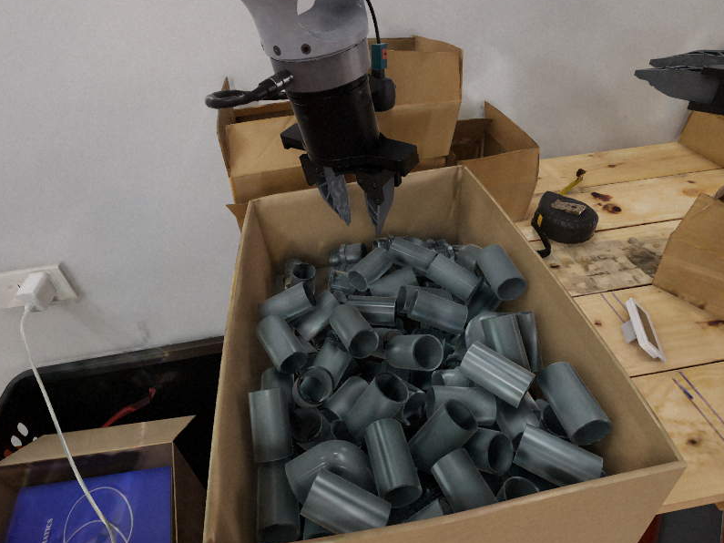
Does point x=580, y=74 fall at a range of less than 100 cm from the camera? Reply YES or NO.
YES
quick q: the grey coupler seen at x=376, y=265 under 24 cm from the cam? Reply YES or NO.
NO
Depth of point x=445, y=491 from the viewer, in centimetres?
Somewhere near 28.7 cm.
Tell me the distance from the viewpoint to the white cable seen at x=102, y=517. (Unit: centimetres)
That's 60.0 cm.
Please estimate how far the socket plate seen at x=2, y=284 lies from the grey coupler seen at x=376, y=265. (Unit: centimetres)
Approximately 69.1 cm.
